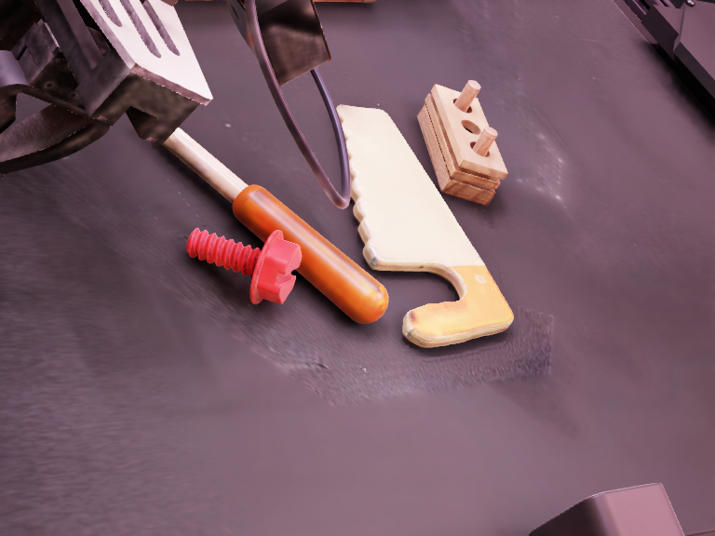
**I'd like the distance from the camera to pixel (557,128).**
About 92.2 cm from the camera.

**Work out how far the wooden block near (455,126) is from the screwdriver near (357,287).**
Roughly 17.2 cm.

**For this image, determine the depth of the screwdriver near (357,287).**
It's roughly 67.1 cm from the lens.

